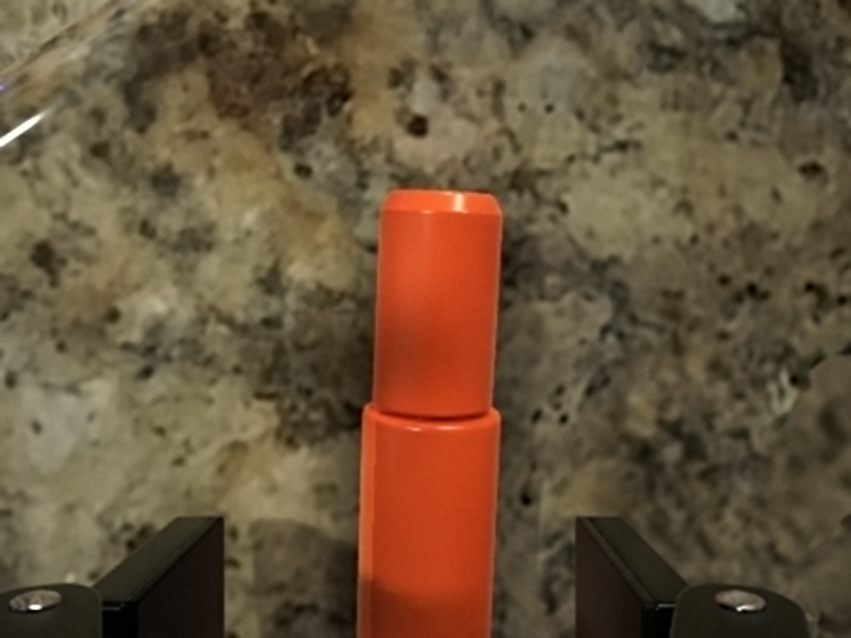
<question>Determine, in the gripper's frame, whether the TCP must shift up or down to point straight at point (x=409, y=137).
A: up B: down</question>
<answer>A</answer>
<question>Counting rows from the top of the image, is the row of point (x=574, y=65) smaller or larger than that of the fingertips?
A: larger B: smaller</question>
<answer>B</answer>
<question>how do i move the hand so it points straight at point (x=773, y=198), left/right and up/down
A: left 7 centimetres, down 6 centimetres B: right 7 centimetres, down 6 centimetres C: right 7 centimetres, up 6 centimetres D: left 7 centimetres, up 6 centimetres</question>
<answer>C</answer>
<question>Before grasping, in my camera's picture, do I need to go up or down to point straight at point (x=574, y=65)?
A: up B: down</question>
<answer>A</answer>
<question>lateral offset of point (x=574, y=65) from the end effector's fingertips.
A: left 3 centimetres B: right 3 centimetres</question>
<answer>B</answer>
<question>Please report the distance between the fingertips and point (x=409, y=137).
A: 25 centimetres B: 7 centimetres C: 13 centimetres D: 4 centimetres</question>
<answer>B</answer>
